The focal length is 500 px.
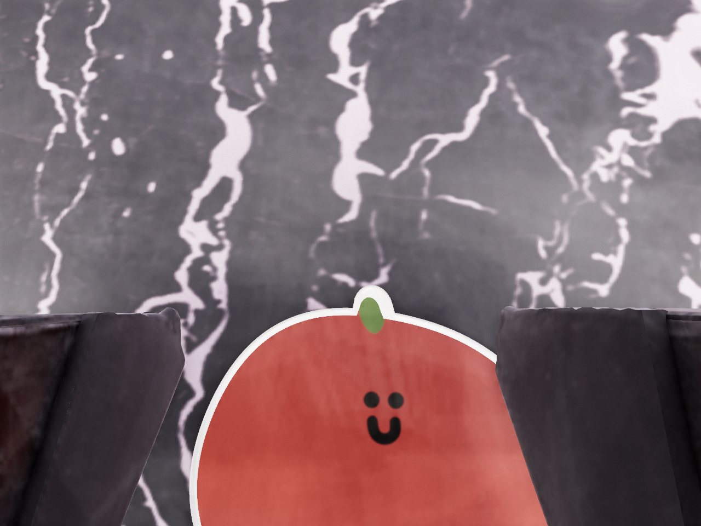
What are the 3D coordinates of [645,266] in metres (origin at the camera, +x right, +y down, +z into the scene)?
(0.077, 0.001, 0.131)

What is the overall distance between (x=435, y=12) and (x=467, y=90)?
2.6 centimetres

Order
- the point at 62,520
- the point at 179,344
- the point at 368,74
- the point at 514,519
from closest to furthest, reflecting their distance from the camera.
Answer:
the point at 62,520 < the point at 179,344 < the point at 514,519 < the point at 368,74

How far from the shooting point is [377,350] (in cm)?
12.4

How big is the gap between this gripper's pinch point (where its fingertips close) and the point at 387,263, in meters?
0.042

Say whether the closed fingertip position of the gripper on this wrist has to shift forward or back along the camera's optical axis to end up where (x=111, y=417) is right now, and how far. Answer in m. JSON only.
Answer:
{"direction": "back", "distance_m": 0.021}

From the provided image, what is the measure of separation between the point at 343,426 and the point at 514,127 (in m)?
0.092

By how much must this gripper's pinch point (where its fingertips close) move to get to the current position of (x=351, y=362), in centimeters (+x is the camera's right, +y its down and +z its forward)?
(0.3, 1.9, 3.2)

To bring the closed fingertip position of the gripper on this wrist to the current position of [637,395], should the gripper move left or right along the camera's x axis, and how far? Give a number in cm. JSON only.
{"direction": "right", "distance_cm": 3.2}

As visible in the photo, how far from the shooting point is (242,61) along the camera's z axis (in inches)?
5.62

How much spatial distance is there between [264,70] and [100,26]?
5.0 cm

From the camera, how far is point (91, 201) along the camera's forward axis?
136mm

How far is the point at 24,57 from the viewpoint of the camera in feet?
0.471

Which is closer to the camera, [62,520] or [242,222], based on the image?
[62,520]

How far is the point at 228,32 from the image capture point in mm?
144

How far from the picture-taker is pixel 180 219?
0.441ft

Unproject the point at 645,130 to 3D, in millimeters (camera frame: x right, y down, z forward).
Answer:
(81, -36, 138)

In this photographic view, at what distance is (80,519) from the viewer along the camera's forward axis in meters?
0.064

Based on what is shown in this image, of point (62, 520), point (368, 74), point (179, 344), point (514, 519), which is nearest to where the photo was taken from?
point (62, 520)

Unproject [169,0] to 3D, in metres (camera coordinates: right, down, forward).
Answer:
(-0.053, -0.076, 0.146)

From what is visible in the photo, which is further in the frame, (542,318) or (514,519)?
(514,519)

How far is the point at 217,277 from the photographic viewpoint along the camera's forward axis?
0.132 metres

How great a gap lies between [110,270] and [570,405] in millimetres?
115

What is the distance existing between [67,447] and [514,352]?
0.222 feet

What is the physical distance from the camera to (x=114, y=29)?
5.70 inches

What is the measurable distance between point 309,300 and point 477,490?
0.061m
